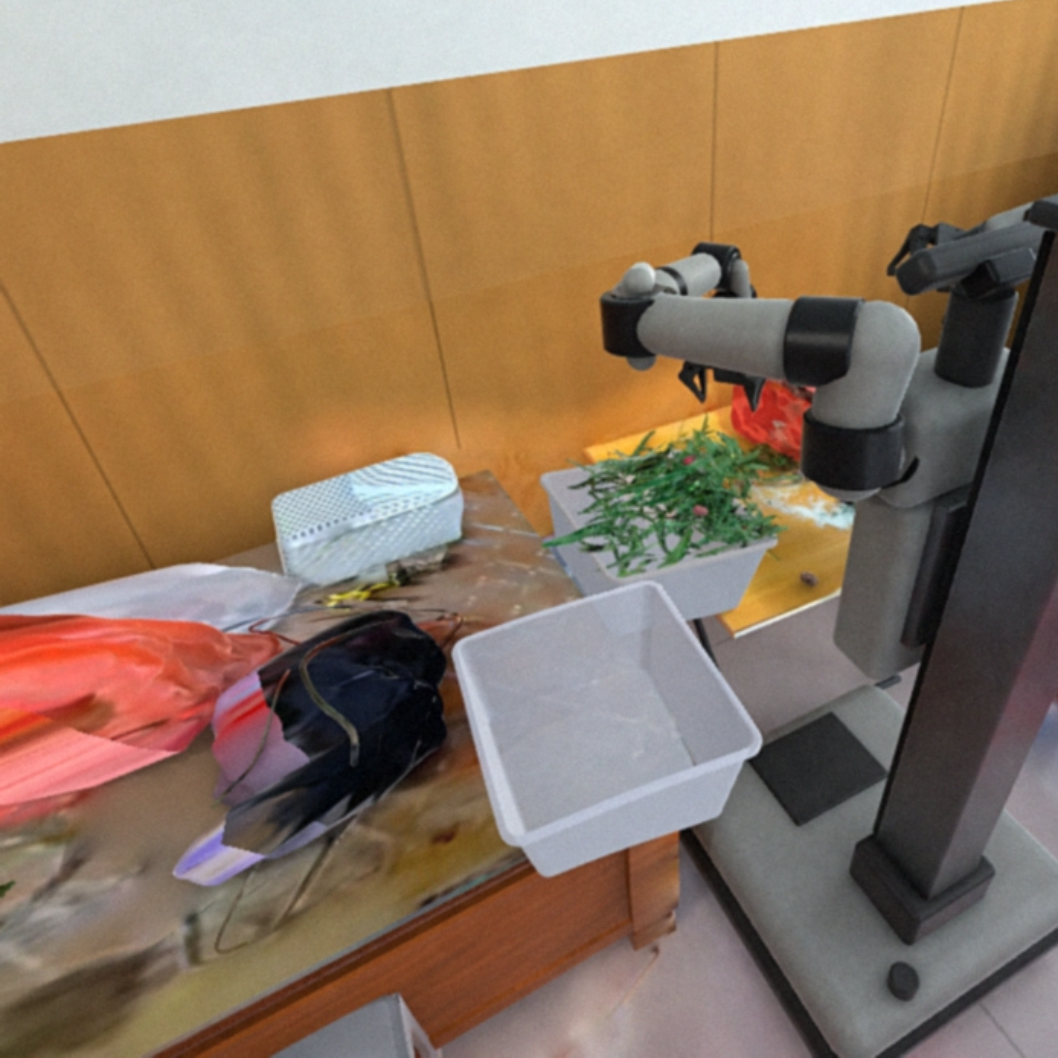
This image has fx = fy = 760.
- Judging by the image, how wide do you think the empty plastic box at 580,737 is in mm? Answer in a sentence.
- Width-wise, the empty plastic box at 580,737 comes in at 302 mm.
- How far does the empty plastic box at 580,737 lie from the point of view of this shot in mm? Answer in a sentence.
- Looking through the camera, the empty plastic box at 580,737 is about 1016 mm away.
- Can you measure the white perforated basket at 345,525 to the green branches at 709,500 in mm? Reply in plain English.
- Straight-line distance, the white perforated basket at 345,525 to the green branches at 709,500: 609 mm.
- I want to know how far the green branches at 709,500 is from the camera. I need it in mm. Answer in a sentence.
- The camera is separated from the green branches at 709,500 by 1166 mm.
